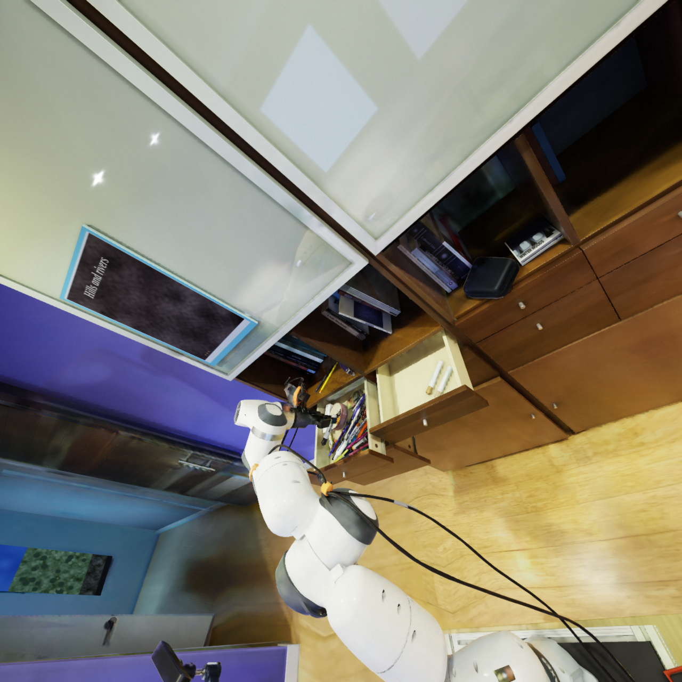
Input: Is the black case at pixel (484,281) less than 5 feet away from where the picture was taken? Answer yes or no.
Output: yes
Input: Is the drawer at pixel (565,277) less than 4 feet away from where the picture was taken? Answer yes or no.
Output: yes
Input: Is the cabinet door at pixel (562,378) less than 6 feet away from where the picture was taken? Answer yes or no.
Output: yes
